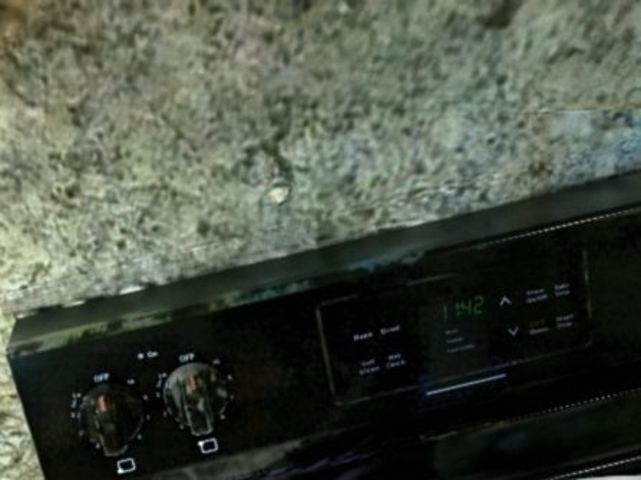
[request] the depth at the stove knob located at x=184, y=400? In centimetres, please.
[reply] 62.7 centimetres
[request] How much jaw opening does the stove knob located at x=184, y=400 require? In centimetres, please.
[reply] 5.4 centimetres
